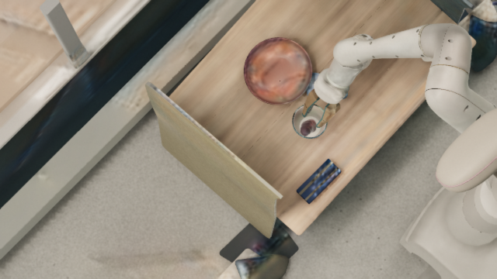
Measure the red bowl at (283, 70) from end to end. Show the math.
Real size: about 20.6 cm
Opposite edges: (253, 95), (301, 47)
Apparent size = sqrt((301 - 253)^2 + (95 - 47)^2) = 68 px
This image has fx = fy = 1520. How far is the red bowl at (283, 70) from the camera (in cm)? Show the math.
Depth = focal length * real size / apparent size = 1520 * 20.6 / 68 = 460.5 cm
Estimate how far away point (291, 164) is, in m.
4.576
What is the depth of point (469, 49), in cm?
395.4
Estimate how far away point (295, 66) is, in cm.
460.4
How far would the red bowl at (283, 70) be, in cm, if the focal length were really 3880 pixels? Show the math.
Depth = focal length * real size / apparent size = 3880 * 20.6 / 68 = 1175.4 cm
